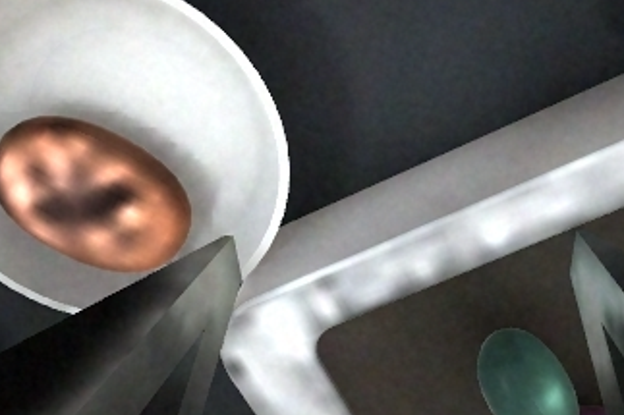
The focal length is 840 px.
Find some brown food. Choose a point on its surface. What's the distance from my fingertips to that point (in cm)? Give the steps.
Where the fingertips would meet: pixel (406, 245), depth ≈ 13.7 cm
Brown food: pixel (91, 182), depth ≈ 22.6 cm
Forward = object depth − fingertip depth = 22.6 − 13.7 = 8.9 cm
Right of the fingertips ≈ -8.8 cm
Down from the fingertips ≈ -1.1 cm
Straight-line distance = √(forward² + right² + down²) = √(8.9² + (-8.8)² + (-1.1)²) = 12.6 cm
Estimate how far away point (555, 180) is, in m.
0.202
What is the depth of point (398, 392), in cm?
23.1
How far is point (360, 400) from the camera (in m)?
0.233
